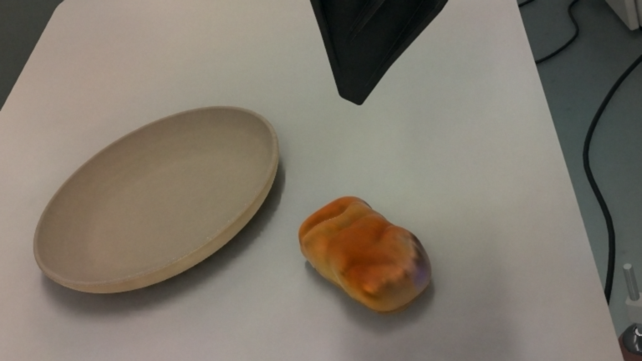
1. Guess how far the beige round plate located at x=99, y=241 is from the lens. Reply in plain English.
Around 0.798 m.
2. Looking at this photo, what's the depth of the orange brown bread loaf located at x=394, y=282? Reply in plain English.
Looks like 0.594 m.
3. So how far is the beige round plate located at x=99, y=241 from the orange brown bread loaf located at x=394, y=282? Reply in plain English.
About 0.310 m.
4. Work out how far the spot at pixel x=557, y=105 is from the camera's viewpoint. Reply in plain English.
The spot at pixel x=557, y=105 sits about 2.118 m away.
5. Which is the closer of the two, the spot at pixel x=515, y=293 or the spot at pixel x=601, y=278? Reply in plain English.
That would be the spot at pixel x=515, y=293.
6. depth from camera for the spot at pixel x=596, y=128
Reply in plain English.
Maybe 2.007 m.
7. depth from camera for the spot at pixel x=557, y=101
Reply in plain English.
That's 2.129 m.
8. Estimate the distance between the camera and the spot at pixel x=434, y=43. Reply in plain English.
I'd say 0.864 m.
